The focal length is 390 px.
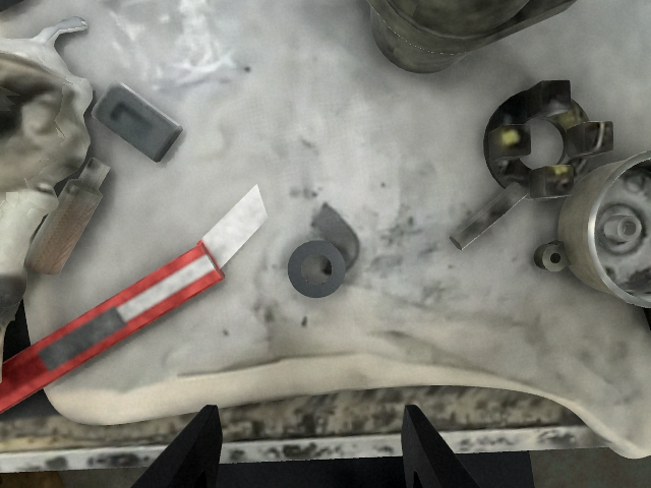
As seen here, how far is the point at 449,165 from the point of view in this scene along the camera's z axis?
0.633 feet

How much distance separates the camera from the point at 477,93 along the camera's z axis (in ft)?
0.63

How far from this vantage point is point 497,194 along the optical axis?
19.4cm

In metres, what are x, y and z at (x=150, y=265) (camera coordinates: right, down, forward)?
(-0.085, 0.011, 0.190)

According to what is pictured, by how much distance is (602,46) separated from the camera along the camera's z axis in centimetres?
19.3

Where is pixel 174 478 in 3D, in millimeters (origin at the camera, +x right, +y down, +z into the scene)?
(-29, 45, 76)

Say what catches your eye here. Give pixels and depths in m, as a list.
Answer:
- small brownish container [68,224]: 0.176 m
- small dark grey block [157,125]: 0.180 m
- red utility knife [49,356]: 0.181 m
- dark brush holder [571,168]: 0.178 m
- small dark grey ring [340,268]: 0.176 m

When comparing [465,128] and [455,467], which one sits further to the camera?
[465,128]

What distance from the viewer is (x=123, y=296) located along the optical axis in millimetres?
181

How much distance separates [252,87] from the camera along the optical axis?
0.19 metres

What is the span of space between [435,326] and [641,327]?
104 mm

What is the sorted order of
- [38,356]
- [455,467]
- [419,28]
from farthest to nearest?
[38,356] > [419,28] > [455,467]

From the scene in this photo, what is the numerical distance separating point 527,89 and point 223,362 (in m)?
0.20

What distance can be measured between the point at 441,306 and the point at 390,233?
4.5 centimetres

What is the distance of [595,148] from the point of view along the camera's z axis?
0.18m

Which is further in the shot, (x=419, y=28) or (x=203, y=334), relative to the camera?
(x=203, y=334)

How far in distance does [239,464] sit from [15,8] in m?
0.74

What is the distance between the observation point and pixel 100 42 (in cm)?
18.6
